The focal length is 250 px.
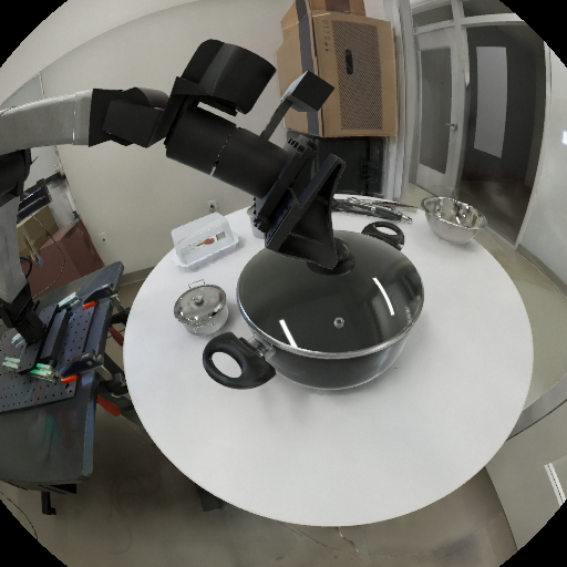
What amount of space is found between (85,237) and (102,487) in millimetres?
1656

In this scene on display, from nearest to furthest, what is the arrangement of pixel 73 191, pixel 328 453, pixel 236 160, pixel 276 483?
pixel 236 160 → pixel 276 483 → pixel 328 453 → pixel 73 191

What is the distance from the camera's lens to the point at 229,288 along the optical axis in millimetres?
493

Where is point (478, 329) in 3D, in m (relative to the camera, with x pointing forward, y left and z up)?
(0.335, -0.348, -0.082)

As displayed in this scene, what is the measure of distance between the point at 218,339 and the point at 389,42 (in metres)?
1.166

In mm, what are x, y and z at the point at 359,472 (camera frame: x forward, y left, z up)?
(215, -87, -218)

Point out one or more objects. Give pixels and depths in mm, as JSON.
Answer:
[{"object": "glass pot lid", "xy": [299, 310], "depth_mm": 255}, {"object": "black cooking pot", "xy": [263, 366], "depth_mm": 229}, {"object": "low steel pot", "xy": [217, 321], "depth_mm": 401}, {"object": "steel bowl", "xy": [450, 218], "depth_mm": 604}, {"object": "clear plastic container", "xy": [214, 226], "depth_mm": 551}]

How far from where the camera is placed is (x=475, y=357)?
11.72 inches

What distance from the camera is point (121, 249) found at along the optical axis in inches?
64.65

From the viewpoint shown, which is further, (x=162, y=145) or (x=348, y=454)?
(x=162, y=145)

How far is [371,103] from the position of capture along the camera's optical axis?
2.437ft

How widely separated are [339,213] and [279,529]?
1.129m

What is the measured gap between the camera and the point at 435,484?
0.179 m

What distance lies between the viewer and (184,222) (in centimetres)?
164.8

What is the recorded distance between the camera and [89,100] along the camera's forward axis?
0.122m

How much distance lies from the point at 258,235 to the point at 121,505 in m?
1.273

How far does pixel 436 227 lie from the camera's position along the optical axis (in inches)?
20.85

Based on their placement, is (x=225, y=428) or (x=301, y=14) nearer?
(x=225, y=428)
